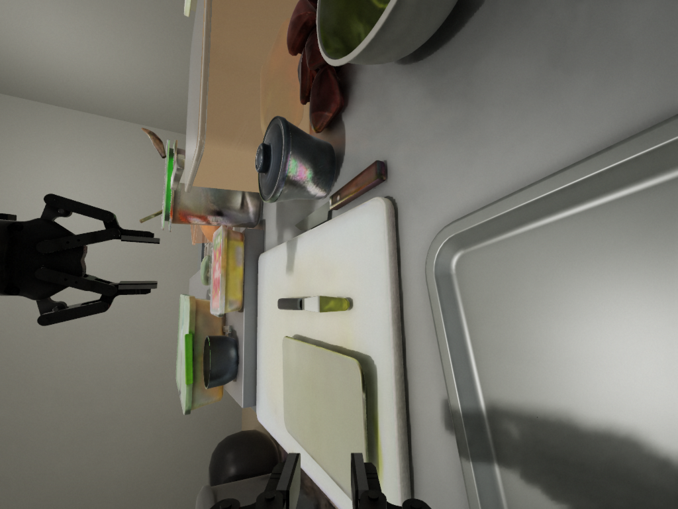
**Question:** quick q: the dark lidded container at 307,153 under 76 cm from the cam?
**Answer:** yes

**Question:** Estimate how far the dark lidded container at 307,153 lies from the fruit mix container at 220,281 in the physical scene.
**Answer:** about 33.1 cm

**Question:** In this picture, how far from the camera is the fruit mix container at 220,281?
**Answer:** about 57.8 cm

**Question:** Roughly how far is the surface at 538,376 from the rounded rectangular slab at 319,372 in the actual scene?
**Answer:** about 22.4 cm

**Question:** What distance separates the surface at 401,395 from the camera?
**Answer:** about 25.9 cm

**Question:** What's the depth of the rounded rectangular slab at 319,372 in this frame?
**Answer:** about 34.1 cm

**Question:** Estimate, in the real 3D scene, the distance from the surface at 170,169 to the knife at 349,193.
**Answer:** about 39.6 cm

